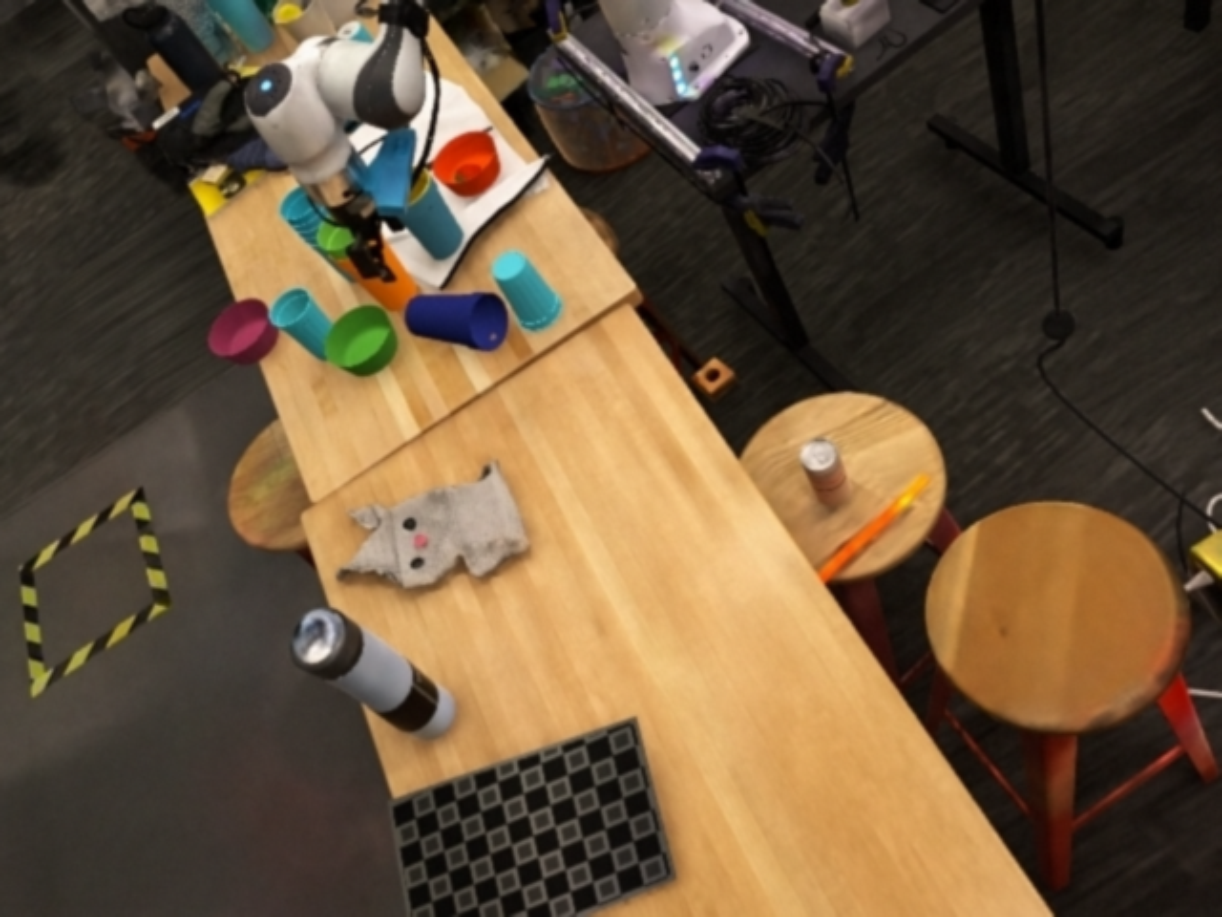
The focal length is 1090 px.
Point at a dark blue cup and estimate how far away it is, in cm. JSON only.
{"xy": [438, 310], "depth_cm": 166.1}
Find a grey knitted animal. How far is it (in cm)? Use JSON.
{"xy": [463, 512], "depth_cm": 149.9}
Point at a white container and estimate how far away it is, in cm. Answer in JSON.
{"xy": [852, 29], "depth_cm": 175.4}
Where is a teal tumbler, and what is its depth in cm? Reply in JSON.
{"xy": [237, 20], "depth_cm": 229.2}
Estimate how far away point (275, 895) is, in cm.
248.8
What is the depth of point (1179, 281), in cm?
243.8
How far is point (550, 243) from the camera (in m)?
1.750
